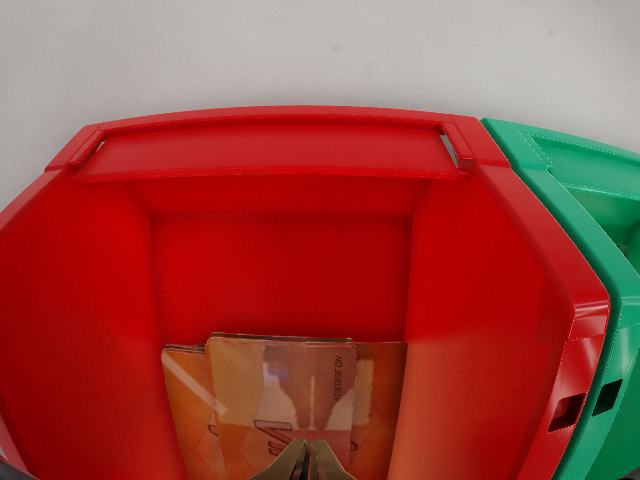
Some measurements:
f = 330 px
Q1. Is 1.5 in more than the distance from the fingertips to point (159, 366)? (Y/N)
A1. N

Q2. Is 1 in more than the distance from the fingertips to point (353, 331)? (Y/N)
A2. N

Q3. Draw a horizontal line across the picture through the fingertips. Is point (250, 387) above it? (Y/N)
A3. Y

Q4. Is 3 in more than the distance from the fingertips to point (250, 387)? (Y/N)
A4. Y

